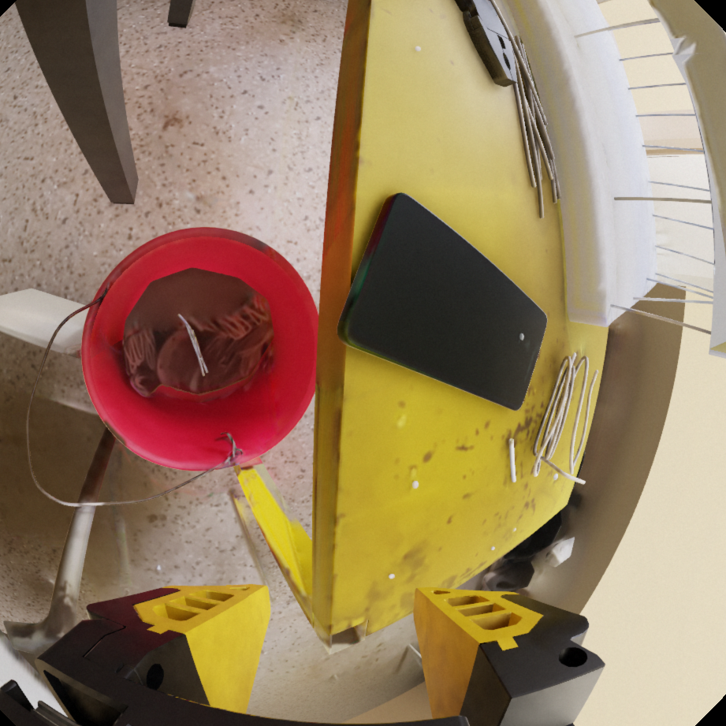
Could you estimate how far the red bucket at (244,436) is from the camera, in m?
The red bucket at (244,436) lies at roughly 0.408 m from the camera.
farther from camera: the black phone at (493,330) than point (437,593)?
yes
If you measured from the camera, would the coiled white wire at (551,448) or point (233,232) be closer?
Of the coiled white wire at (551,448) and point (233,232), the camera is closer to the coiled white wire at (551,448).
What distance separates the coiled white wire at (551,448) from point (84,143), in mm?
The segment joining the coiled white wire at (551,448) and point (84,143) has a length of 489 mm.
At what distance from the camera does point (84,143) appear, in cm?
Point (84,143) has a depth from the camera of 20.2 cm.
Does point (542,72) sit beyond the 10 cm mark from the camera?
yes
